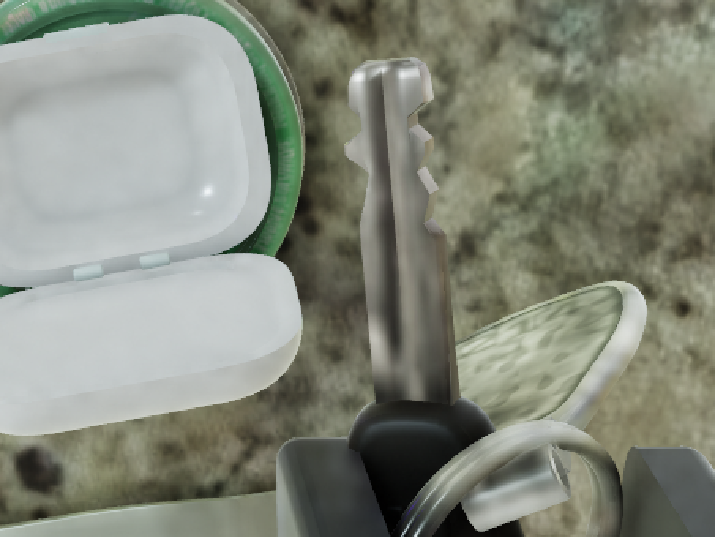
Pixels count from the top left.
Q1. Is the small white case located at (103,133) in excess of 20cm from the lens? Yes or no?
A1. Yes.

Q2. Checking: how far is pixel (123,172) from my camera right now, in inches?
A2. 13.2in or so.

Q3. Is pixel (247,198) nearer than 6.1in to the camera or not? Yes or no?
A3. No.

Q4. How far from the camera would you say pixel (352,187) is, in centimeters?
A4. Estimated at 36.1cm.

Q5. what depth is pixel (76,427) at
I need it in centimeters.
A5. Approximately 29.8cm.

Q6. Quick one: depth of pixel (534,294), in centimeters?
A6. Around 37.1cm.

